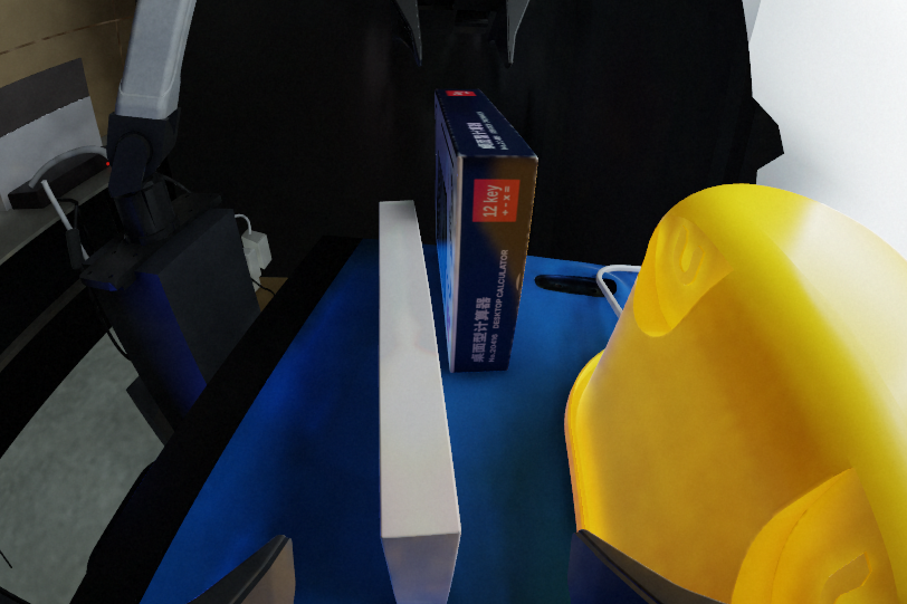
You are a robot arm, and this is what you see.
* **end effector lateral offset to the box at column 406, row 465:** 0.5 cm left
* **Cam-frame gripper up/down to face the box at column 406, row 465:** Up
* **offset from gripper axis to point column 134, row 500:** 15.7 cm left, then 4.6 cm down
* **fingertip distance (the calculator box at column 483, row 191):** 15.9 cm
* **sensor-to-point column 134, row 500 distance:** 19.0 cm
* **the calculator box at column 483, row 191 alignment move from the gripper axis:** 2.9 cm right, then 11.3 cm up
